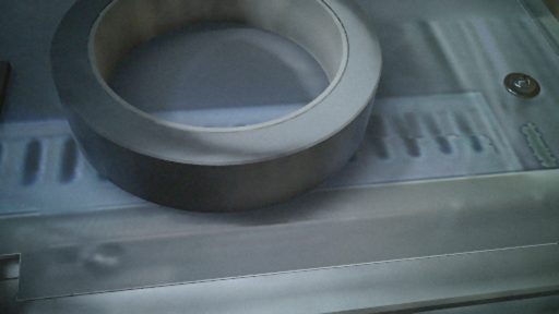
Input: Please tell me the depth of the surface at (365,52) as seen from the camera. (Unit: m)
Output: Roughly 0.174 m
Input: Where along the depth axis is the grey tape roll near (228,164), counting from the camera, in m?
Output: Roughly 0.142 m
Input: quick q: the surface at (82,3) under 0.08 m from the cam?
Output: No
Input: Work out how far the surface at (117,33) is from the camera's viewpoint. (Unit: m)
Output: Roughly 0.190 m
